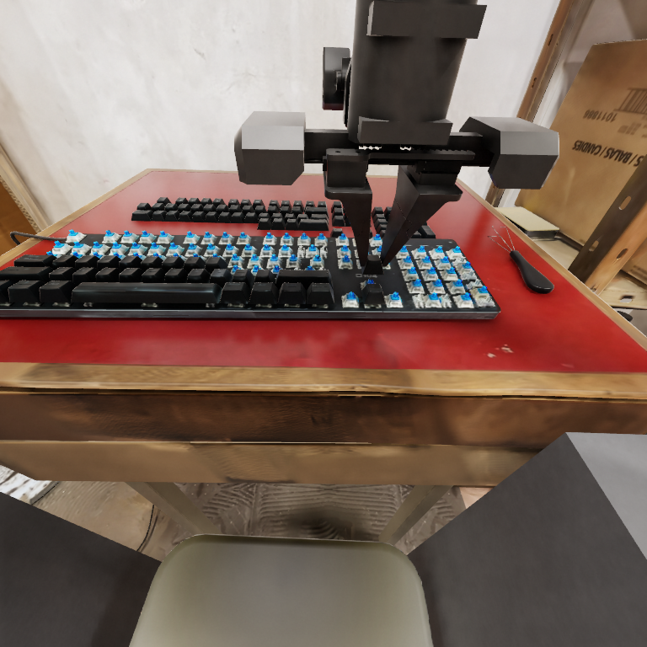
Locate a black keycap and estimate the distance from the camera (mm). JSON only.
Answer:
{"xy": [263, 294], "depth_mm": 228}

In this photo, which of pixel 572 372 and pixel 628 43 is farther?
pixel 628 43

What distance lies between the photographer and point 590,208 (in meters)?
0.433

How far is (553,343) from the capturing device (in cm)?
23.3

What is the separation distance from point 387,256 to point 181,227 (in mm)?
296

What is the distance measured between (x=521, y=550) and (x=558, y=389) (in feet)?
0.418

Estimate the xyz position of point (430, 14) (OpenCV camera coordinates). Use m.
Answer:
(0.046, -0.132, 0.120)

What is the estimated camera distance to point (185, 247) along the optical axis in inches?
11.84

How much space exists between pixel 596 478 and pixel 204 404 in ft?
0.819

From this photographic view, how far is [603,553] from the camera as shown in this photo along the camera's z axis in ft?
0.498

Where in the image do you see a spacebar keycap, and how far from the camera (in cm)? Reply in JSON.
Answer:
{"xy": [173, 292], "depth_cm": 22.6}

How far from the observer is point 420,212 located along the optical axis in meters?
0.184

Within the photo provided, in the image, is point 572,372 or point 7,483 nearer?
point 572,372

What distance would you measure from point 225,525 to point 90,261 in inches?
33.50

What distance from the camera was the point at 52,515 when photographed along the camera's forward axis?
34.5 centimetres

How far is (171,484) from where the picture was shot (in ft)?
1.590

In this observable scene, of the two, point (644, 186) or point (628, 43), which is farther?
point (628, 43)

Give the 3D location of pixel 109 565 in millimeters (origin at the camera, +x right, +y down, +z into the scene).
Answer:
(-338, 383, 444)

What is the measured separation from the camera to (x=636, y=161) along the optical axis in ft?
1.233
